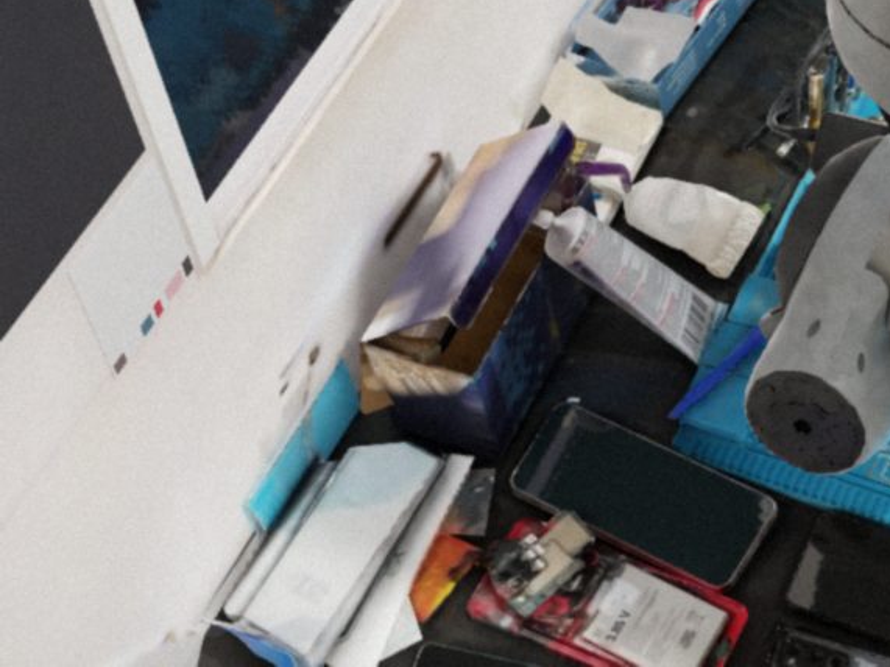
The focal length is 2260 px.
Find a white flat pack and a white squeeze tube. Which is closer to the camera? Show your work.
White flat pack: pixel (323, 571), depth ≈ 140.0 cm
White squeeze tube: pixel (685, 218), depth ≈ 154.8 cm
Compare the depths: 140.0 < 154.8
Closer to the camera: white flat pack
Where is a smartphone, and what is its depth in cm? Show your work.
Location: (627, 501)
Edge pixels: (532, 441), (754, 552)
Span in pixels = √((754 − 532)² + (552 − 441)²) = 248 px
Real span ≈ 16.5 cm
Depth = focal length × real span / span in pixels = 2260 × 16.5 / 248 = 150.4 cm
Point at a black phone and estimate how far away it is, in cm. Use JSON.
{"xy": [878, 568], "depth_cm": 137.4}
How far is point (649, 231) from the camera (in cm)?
154.9
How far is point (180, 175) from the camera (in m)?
1.230
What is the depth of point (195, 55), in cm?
121.5
